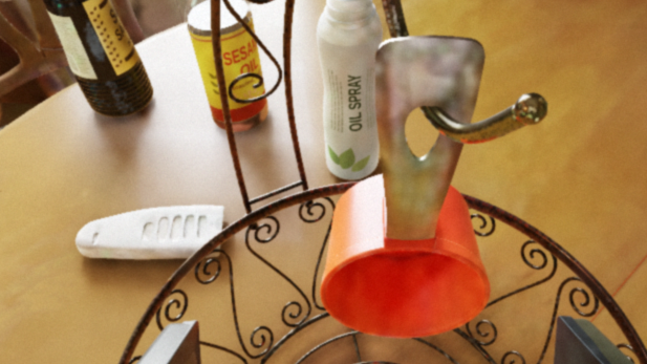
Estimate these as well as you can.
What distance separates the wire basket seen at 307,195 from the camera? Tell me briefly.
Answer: Around 37.3cm.
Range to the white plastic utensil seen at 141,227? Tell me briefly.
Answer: About 47.6cm.
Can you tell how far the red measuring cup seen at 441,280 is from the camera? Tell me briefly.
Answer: 19.5cm.
